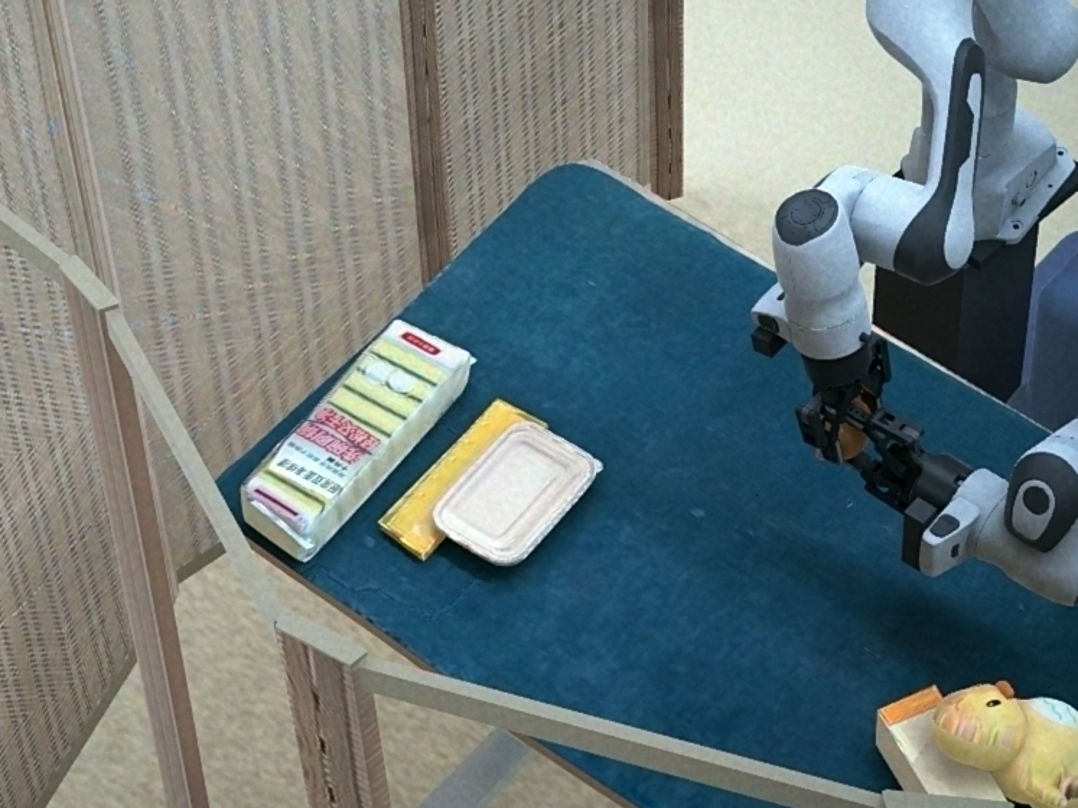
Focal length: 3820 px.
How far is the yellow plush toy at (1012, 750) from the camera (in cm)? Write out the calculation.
Actual size ≈ 10.9 cm
Opposite edges: (996, 783), (1039, 698)
Size in pixels = √((1039 − 996)² + (783 − 698)²) = 95 px
Distance from the camera = focal length × actual size ÷ size in pixels = 3820 × 10.9 ÷ 95 = 438.3 cm
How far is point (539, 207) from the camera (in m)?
4.742
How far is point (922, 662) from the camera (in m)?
4.290
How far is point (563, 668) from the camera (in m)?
4.319
